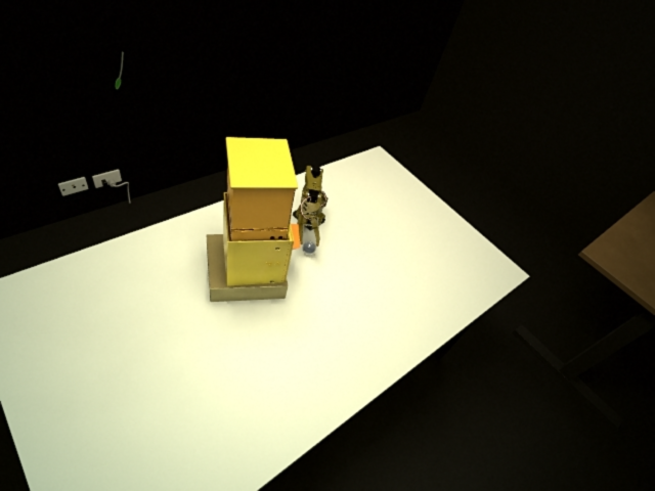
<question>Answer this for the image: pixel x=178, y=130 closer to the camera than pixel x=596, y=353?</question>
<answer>no</answer>
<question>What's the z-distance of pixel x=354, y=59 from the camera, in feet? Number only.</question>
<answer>9.3</answer>
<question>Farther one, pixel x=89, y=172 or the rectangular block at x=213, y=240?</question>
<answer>pixel x=89, y=172</answer>
